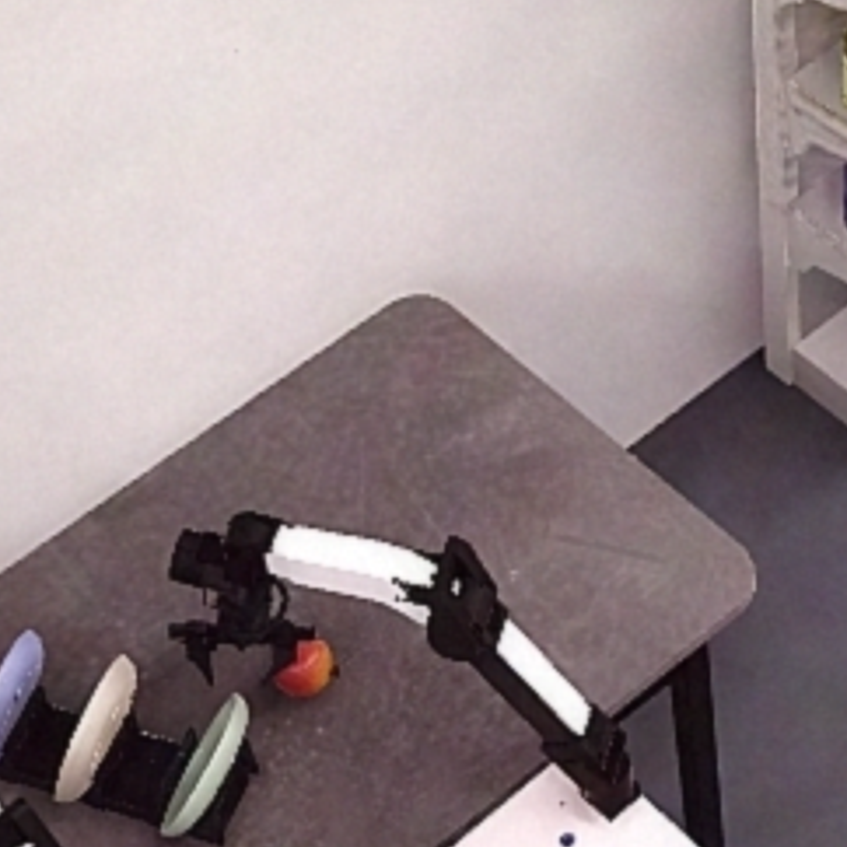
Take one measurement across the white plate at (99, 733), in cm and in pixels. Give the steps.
Physical size ~ 18.8 cm
Edge pixels: (62, 801), (131, 661)
Size in pixels = sqrt((131 - 62)**2 + (801 - 661)**2) = 156 px
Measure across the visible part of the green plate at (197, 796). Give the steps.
Physical size ~ 18.0 cm
Edge pixels: (174, 835), (242, 700)
Size in pixels = sqrt((242 - 174)**2 + (835 - 700)**2) = 151 px
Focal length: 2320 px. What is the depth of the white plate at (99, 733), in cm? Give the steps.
Depth = focal length * physical size / size in pixels = 2320 * 18.8 / 156 = 279.6 cm
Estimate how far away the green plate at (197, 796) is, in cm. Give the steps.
Depth = focal length * physical size / size in pixels = 2320 * 18.0 / 151 = 276.6 cm
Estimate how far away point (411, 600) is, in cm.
253.2
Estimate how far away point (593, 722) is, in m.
2.703
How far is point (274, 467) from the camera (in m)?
3.187
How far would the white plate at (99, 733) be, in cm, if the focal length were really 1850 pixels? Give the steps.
Depth = focal length * physical size / size in pixels = 1850 * 18.8 / 156 = 222.9 cm
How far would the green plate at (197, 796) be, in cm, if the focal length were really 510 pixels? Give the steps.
Depth = focal length * physical size / size in pixels = 510 * 18.0 / 151 = 60.8 cm
